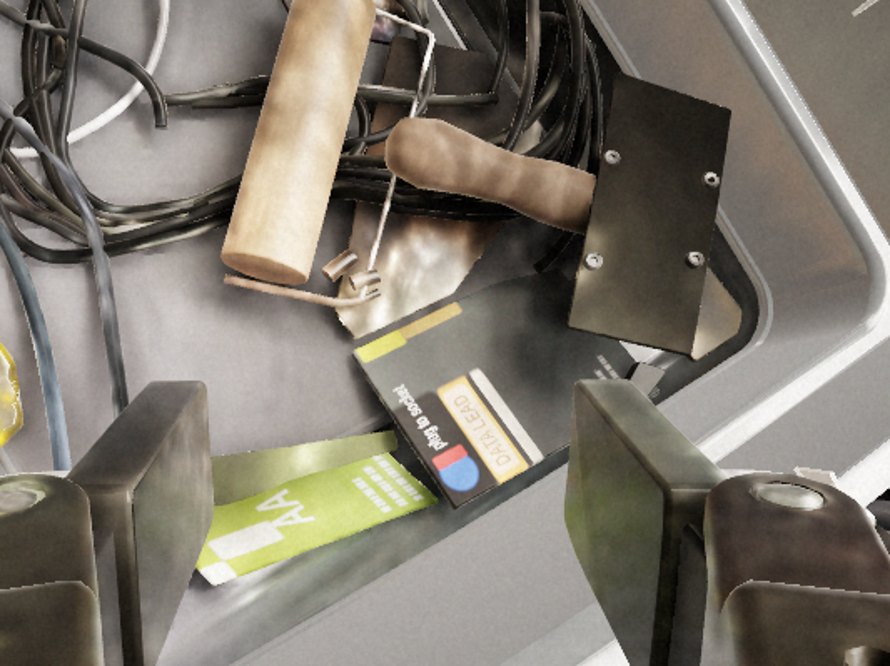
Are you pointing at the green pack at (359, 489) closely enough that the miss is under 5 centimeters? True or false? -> False
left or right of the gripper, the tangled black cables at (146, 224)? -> left
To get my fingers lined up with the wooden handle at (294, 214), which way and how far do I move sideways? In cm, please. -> left 3.0
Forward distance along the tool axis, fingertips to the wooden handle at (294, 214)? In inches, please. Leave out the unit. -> 8.2
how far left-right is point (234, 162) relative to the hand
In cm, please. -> left 5.8
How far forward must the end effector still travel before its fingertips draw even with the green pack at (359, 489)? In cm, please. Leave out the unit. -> 19.8
